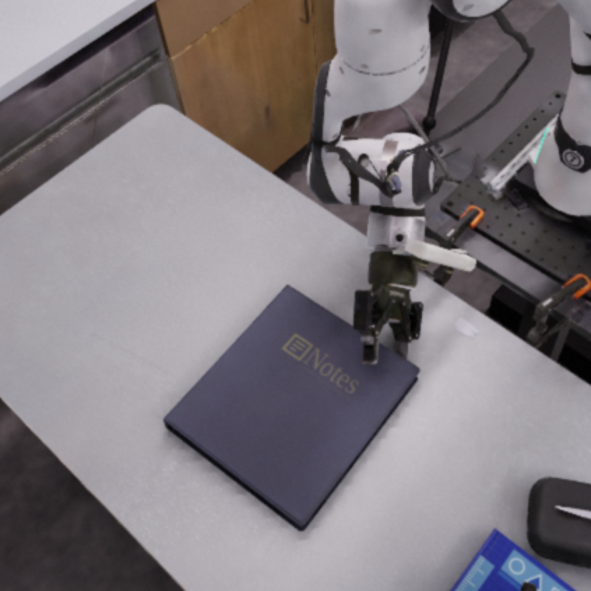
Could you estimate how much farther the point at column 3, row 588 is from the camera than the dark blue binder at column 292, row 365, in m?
0.65 meters
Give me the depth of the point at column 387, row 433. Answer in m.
1.19 meters
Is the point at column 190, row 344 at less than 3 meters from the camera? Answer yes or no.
yes
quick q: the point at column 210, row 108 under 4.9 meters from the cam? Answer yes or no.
yes
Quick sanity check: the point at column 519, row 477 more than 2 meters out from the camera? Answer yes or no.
no
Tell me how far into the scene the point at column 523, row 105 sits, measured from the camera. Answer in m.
1.45 meters
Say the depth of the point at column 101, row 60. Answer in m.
1.64 meters
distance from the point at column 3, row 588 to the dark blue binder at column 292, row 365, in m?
1.08 meters
